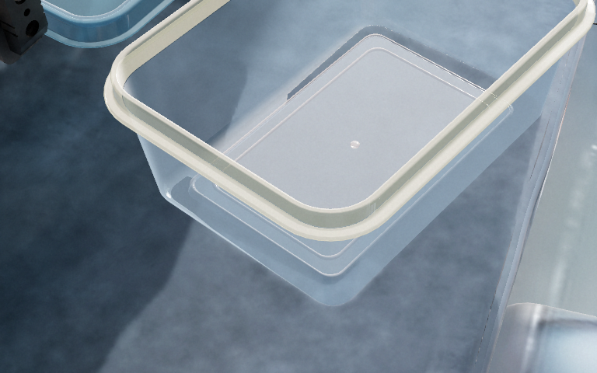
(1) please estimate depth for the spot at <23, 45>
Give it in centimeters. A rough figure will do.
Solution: ~45 centimeters.
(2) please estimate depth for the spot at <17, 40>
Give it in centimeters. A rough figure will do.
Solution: ~45 centimeters.
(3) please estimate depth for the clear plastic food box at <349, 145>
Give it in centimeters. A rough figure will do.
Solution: ~46 centimeters.
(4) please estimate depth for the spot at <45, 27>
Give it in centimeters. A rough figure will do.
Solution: ~46 centimeters.
